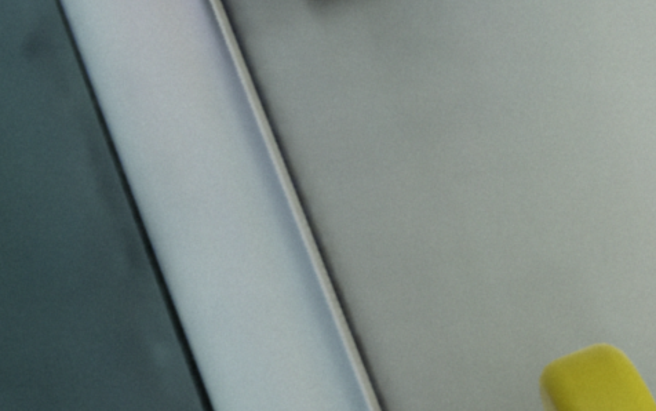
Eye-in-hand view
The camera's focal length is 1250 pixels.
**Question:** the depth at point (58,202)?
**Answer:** 19.2 centimetres.

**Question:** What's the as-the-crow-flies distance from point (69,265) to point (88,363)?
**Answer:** 1.5 centimetres.

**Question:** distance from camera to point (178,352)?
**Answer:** 18.8 centimetres.

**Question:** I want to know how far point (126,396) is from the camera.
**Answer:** 18.8 centimetres.

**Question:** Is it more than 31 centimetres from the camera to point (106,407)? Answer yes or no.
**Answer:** No.

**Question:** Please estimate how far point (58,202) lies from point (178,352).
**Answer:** 2.9 centimetres.

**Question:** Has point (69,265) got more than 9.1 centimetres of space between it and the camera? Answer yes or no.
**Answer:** Yes.

